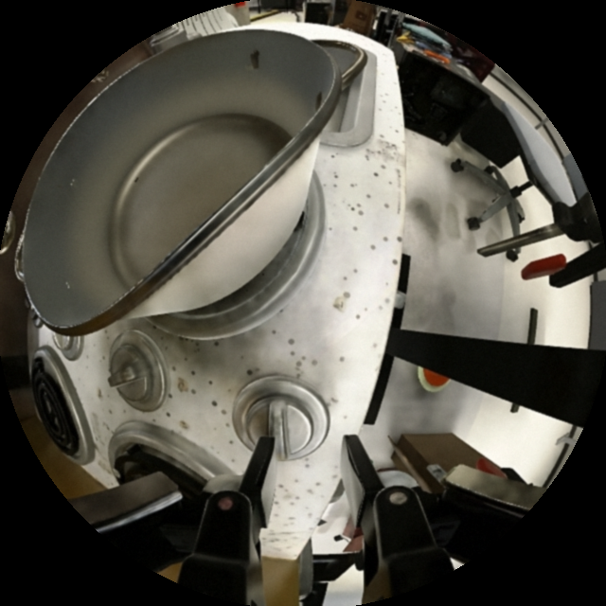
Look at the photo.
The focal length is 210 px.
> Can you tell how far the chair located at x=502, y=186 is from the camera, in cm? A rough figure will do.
58 cm
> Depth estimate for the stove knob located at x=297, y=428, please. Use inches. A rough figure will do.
4 in
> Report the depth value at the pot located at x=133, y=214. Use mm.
87 mm
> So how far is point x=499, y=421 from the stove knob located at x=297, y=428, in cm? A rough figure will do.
137 cm
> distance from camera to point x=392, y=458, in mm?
634 mm
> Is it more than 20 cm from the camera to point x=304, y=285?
No
